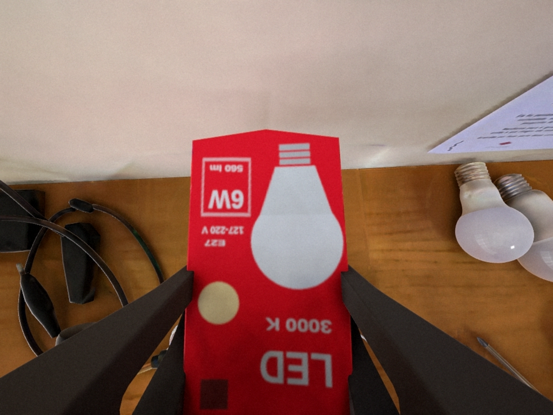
Depth reading at the black electrical connector at (78, 243), in m?
0.209 metres
Relative to the red bulb box at (285, 233), how far back does the paper sheet at (514, 120) sit, in m?
0.074 metres
Distance of the small white light bulb at (512, 232) from the lens, in m?
0.199 metres
Please compute the straight-line distance between the paper sheet at (514, 120) and point (223, 270). Measure in m.
0.205 metres
Please tell me whether point (459, 120) or point (347, 161) is farther from the camera.
point (347, 161)
How long would a straight line from the black electrical connector at (78, 243) to the red bulb box at (285, 233) be, in m?
0.214 metres
